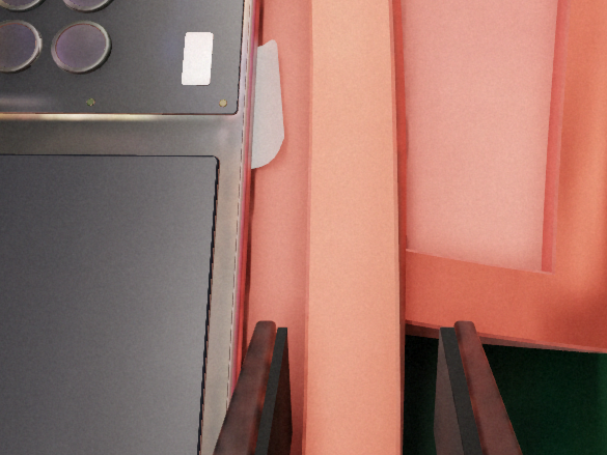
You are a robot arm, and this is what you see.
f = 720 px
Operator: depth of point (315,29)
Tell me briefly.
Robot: About 18.5 cm.
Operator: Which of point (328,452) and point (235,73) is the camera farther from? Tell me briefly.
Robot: Point (235,73), it's more distant.
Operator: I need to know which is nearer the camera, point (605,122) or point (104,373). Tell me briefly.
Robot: The closer one is point (104,373).
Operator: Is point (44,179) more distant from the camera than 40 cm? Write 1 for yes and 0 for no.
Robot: 0
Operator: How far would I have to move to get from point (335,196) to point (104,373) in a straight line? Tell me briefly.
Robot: The distance is about 6.7 cm.
